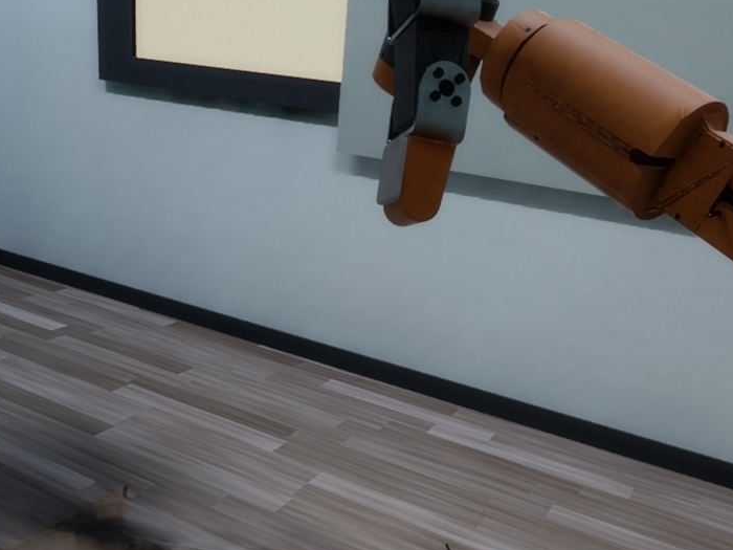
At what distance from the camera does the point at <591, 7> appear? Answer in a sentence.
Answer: The point at <591, 7> has a depth from the camera of 198.0 centimeters.
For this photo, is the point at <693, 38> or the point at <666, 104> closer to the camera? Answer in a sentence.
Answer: Of the point at <666, 104> and the point at <693, 38>, the one nearer the lens is the point at <666, 104>.
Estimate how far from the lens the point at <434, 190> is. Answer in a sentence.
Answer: Along the camera's viewing axis, the point at <434, 190> is 27.7 centimeters out.
